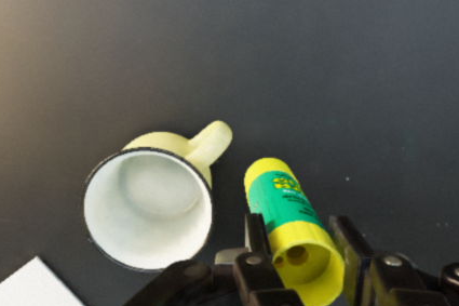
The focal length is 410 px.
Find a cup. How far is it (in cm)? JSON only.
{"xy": [172, 210], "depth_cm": 37.3}
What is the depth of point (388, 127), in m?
0.359
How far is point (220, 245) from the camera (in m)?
0.390
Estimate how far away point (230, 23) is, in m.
0.336
